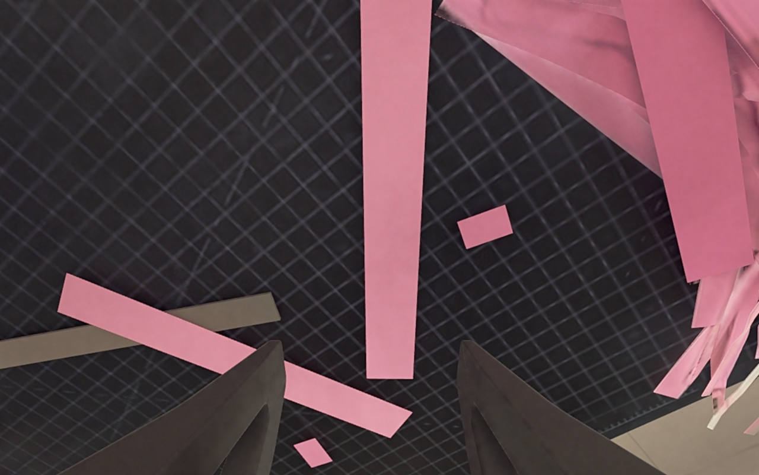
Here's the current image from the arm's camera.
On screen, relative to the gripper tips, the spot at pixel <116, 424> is lower.
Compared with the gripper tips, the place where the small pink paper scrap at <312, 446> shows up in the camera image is lower.
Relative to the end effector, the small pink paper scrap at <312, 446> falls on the left.
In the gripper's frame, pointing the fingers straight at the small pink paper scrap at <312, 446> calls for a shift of 0.031 m left and 0.101 m down.
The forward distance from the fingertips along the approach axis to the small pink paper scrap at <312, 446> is 0.050 m.
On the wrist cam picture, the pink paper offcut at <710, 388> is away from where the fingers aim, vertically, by 0.054 m down.
